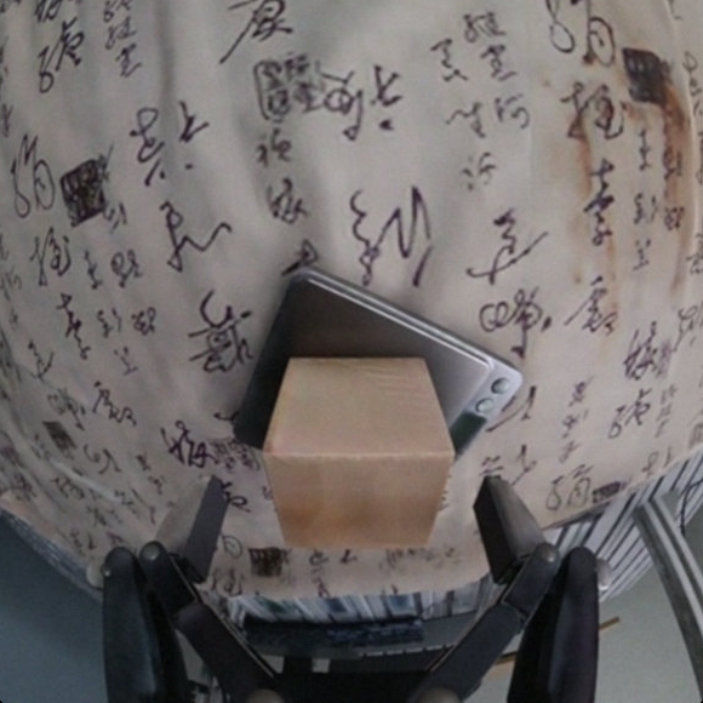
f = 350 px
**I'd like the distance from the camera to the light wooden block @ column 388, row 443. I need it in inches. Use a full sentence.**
From the lens, the light wooden block @ column 388, row 443 is about 4.1 inches away.

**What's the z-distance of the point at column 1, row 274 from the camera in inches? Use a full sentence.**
The point at column 1, row 274 sits 5.8 inches from the camera.

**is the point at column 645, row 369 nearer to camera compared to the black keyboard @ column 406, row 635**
Yes.

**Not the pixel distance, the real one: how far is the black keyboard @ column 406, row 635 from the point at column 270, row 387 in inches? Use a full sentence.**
The distance from the black keyboard @ column 406, row 635 to the point at column 270, row 387 is 17.7 inches.

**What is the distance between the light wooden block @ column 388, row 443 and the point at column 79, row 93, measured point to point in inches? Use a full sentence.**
The distance of the light wooden block @ column 388, row 443 from the point at column 79, row 93 is about 8.7 inches.

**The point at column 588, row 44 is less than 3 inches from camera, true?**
No.

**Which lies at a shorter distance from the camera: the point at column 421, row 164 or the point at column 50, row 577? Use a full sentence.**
Out of the point at column 421, row 164 and the point at column 50, row 577, closest to the camera is the point at column 421, row 164.

